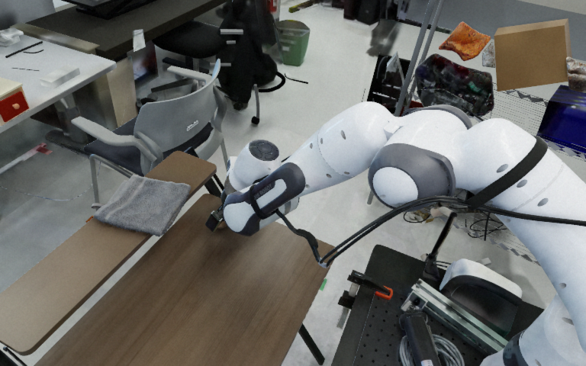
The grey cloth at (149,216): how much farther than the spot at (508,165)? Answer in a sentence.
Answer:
With the spot at (508,165) set to zero depth, the grey cloth at (149,216) sits at 46.1 cm.
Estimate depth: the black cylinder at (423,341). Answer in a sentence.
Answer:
The black cylinder at (423,341) is at a depth of 81.8 cm.
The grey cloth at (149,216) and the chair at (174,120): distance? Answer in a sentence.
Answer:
The grey cloth at (149,216) and the chair at (174,120) sit about 68.6 cm from each other.
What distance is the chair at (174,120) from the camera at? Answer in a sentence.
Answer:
The estimated depth of the chair at (174,120) from the camera is 157.3 cm.
